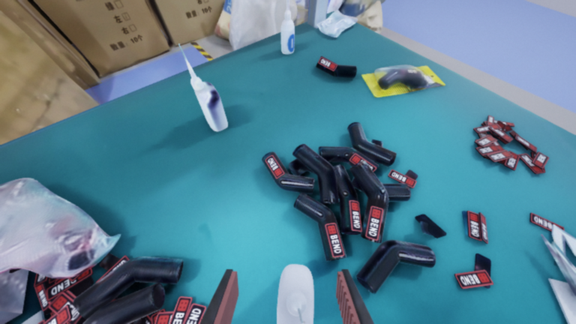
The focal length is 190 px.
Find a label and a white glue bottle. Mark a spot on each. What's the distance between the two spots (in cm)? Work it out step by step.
Label: pixel (412, 183), depth ≈ 26.4 cm
White glue bottle: pixel (292, 299), depth ≈ 13.6 cm
Difference across the image ≈ 18.0 cm
Depth difference = 26.4 − 13.6 = 12.8 cm
Distance = √(difference across the image² + depth difference²) = √(18.0² + 12.8²) = 22.1 cm
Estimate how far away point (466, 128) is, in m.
0.322
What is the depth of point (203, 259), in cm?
22.1
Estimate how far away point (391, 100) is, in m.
0.356
